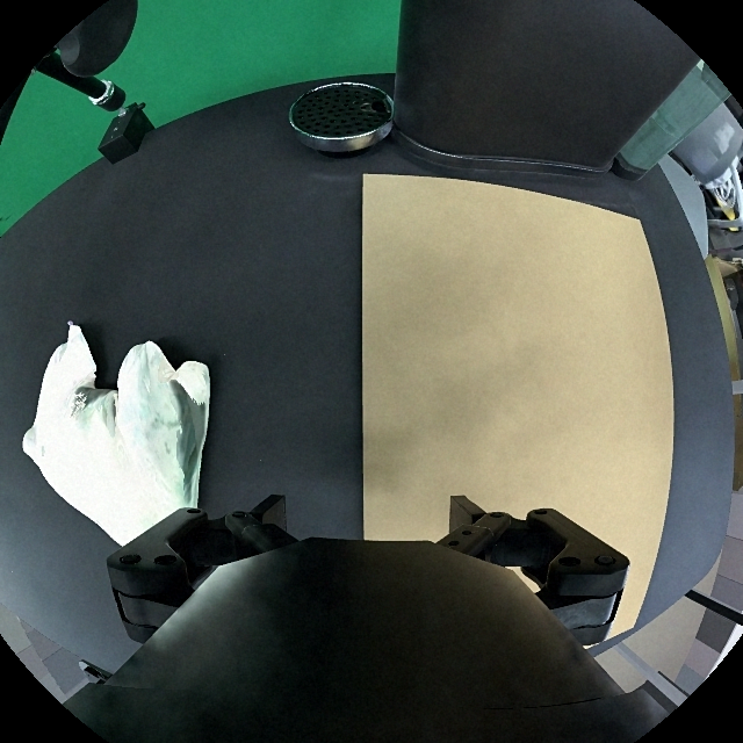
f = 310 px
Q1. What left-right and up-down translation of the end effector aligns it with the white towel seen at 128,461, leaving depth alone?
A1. 17.9 centimeters left / 1.2 centimeters up

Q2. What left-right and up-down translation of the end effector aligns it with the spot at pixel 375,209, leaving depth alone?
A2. 0.5 centimeters right / 20.6 centimeters up

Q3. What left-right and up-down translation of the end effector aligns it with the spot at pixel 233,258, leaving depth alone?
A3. 10.5 centimeters left / 17.1 centimeters up

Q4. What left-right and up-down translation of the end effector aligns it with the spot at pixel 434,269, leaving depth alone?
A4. 4.7 centimeters right / 15.5 centimeters up

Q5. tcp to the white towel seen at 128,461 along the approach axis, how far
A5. 1.3 centimeters

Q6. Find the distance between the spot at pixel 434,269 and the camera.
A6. 21.3 centimeters

